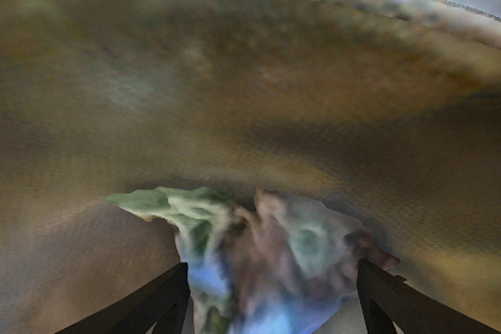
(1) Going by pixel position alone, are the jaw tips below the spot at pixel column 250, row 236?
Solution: Yes.
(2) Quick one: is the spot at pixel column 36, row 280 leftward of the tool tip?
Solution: Yes
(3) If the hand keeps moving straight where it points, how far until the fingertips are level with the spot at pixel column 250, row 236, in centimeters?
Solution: Around 1.0 cm to go.
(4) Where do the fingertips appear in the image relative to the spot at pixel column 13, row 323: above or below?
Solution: In the image, the fingertips are above the spot at pixel column 13, row 323.
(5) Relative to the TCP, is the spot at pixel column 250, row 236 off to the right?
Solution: No
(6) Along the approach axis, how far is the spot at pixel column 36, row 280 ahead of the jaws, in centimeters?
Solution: 0.5 cm forward.
